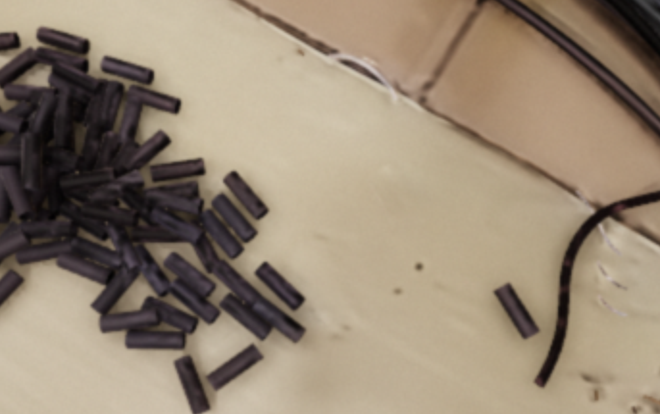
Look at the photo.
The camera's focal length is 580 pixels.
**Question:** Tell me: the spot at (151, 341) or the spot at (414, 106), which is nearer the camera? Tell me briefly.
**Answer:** The spot at (151, 341) is closer to the camera.

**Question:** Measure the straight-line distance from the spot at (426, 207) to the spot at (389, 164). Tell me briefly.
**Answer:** My estimate is 0.9 in.

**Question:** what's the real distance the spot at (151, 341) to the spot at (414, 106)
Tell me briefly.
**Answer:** That's roughly 5.5 in.

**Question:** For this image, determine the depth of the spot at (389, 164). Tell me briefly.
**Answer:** 9.3 in.

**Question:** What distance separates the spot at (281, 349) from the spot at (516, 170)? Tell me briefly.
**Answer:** Roughly 4.6 in in a straight line.

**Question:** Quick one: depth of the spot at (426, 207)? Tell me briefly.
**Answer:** About 9.1 in.

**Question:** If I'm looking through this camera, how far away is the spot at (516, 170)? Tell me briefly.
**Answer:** Roughly 9.4 in from the viewpoint.

